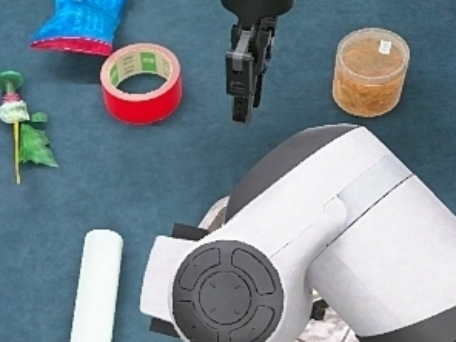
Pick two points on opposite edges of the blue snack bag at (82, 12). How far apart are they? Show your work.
Actual size ≈ 8.9 cm
Edge pixels: (55, 5), (118, 23)
Apparent size = √((118 - 55)² + (23 - 5)²) = 66 px
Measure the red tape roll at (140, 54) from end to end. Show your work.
Actual size ≈ 10.7 cm
Edge pixels: (138, 43), (144, 122)
Apparent size = √((144 - 138)² + (122 - 43)²) = 79 px
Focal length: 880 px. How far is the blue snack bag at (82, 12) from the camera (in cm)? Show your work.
Distance from the camera = focal length · actual size / apparent size = 880 · 8.9 / 66 = 118.7 cm
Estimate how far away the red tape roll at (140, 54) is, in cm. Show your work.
Distance from the camera = focal length · actual size / apparent size = 880 · 10.7 / 79 = 119.2 cm
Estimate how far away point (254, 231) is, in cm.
52.6
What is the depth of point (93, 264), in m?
0.978
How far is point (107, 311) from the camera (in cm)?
95.2
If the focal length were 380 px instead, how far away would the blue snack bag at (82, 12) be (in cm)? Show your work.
Distance from the camera = focal length · actual size / apparent size = 380 · 8.9 / 66 = 51.2 cm
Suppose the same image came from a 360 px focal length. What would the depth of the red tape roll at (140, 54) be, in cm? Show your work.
Distance from the camera = focal length · actual size / apparent size = 360 · 10.7 / 79 = 48.8 cm
